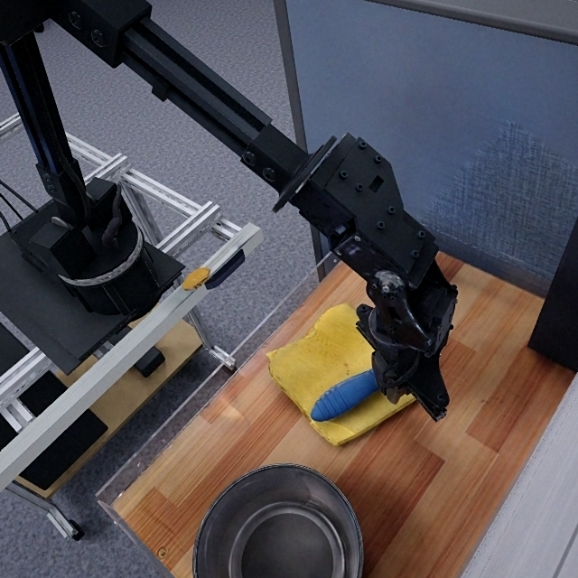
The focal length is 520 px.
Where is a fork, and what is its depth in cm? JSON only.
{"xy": [364, 386], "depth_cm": 45.0}
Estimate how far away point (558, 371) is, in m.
0.460
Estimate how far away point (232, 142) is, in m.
0.288
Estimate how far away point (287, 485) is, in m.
0.415
